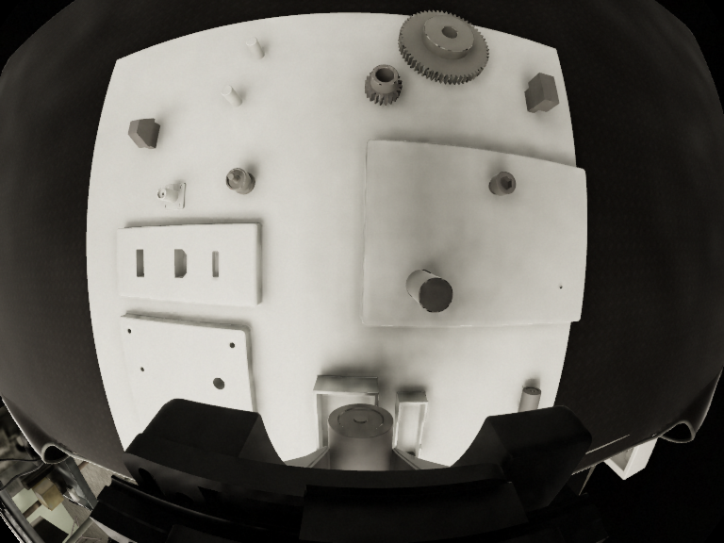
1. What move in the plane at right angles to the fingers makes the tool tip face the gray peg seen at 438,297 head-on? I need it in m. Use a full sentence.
Centering the claw on the gray peg seen at 438,297 means moving it 0.036 m right and 0.083 m up.
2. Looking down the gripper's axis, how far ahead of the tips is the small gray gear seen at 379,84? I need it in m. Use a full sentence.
The forward distance from the fingertips along the gripper's axis to the small gray gear seen at 379,84 is 0.067 m.
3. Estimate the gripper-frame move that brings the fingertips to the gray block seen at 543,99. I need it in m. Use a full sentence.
For the jaws to reach the gray block seen at 543,99, they need to travel 0.116 m right, 0.194 m up and 0.064 m forward.
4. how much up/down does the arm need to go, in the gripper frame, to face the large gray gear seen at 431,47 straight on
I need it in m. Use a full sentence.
For the arm to point straight at the large gray gear seen at 431,47, its up/down shift in the gripper's own frame is 0.224 m up.
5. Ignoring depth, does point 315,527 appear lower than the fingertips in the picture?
Yes.
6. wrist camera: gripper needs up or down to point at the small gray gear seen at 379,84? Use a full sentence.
To line up on the small gray gear seen at 379,84, the camera view shows the gripper should go up.
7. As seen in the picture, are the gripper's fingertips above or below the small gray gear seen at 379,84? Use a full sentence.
The gripper's fingertips appear below the small gray gear seen at 379,84 in the picture.
